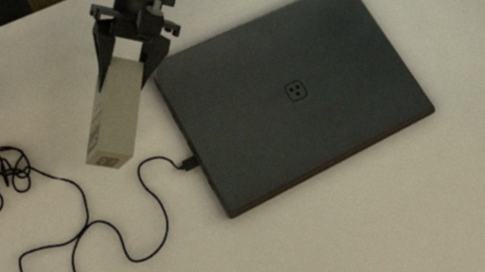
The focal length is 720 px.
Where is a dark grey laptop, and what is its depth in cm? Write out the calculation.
Pixel: (238, 122)
Edges: (254, 19), (332, 167)
Size in the image = √((332 − 254)² + (167 − 19)²) = 167 px
Actual size ≈ 24.5 cm
Distance = focal length × actual size ÷ size in the image = 720 × 24.5 ÷ 167 = 105.6 cm
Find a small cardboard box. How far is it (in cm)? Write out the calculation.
Pixel: (124, 75)
Edges: (108, 166), (123, 58)
Size in the image = √((123 − 108)² + (166 − 58)²) = 109 px
Actual size ≈ 13.1 cm
Distance = focal length × actual size ÷ size in the image = 720 × 13.1 ÷ 109 = 86.5 cm
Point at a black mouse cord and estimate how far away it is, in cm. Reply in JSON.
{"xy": [6, 178], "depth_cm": 93.4}
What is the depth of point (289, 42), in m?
1.07
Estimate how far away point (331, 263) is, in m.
0.96
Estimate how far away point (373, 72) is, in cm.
106.2
